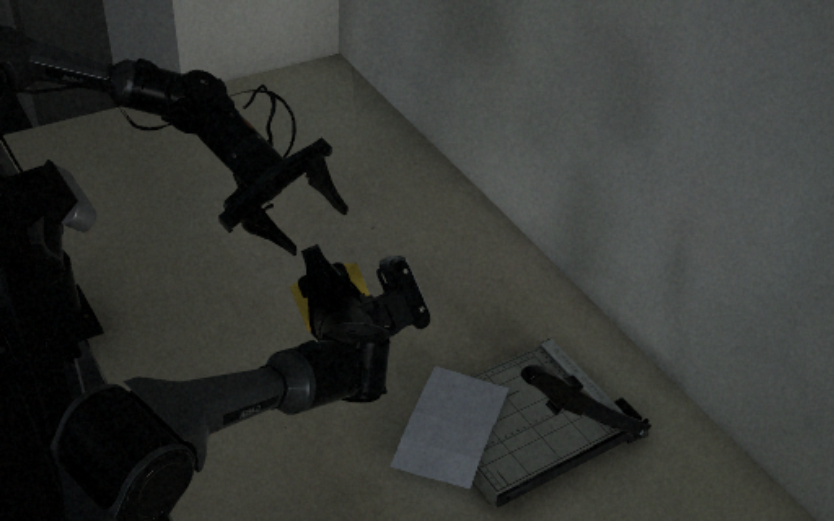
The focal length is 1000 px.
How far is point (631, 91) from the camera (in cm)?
138.4
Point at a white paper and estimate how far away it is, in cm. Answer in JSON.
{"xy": [463, 433], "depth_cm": 128.3}
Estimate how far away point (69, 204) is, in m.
0.908
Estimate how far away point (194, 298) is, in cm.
149.8
